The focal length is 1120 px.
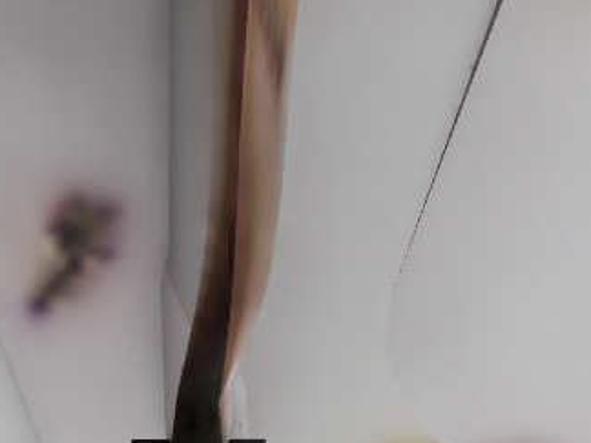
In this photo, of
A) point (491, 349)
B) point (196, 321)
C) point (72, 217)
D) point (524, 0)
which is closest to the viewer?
point (196, 321)

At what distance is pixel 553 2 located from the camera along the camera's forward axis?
0.843ft

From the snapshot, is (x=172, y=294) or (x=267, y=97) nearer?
(x=267, y=97)

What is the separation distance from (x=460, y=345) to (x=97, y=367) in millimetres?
103

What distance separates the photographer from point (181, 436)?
0.617ft

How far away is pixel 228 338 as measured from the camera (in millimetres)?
188

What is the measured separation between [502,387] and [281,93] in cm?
19.3

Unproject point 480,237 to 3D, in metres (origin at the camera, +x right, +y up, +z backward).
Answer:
(0.048, -0.004, -0.299)

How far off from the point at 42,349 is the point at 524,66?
15.2 centimetres

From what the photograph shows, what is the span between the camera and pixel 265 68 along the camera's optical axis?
0.160 meters

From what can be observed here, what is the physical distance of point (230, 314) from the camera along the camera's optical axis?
18.6cm

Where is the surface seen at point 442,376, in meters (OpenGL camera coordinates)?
(0.042, -0.045, -0.331)

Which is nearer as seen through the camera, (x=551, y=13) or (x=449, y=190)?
(x=551, y=13)

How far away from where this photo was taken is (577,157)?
28.2 centimetres

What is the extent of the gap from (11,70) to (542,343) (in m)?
0.165

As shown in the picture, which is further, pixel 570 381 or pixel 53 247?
pixel 570 381

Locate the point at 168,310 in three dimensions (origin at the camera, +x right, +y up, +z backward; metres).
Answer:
(-0.033, -0.023, -0.293)

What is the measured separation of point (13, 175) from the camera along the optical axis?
0.916ft

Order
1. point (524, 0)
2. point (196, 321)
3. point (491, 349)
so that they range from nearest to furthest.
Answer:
1. point (196, 321)
2. point (524, 0)
3. point (491, 349)

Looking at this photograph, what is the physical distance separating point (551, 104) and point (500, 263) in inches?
1.99

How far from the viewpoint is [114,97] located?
0.870ft

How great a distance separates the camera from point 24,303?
304 millimetres

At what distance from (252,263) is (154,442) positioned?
4.2 centimetres
